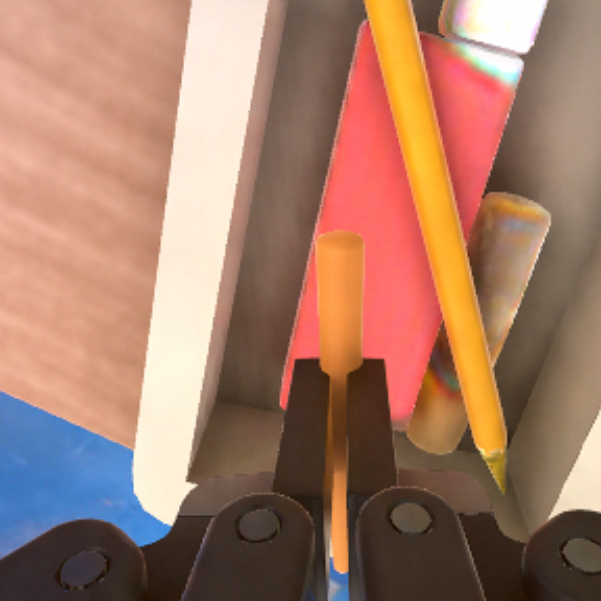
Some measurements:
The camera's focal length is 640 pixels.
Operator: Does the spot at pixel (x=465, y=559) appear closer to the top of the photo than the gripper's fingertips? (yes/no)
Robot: No.
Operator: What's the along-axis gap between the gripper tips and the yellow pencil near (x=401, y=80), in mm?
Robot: Looks like 28mm.
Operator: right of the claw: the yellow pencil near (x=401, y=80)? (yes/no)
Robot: Yes.
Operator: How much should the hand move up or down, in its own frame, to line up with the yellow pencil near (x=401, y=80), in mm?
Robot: The gripper should go 55mm up.
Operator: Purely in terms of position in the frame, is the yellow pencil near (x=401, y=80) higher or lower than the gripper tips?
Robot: The yellow pencil near (x=401, y=80) is higher in the frame.
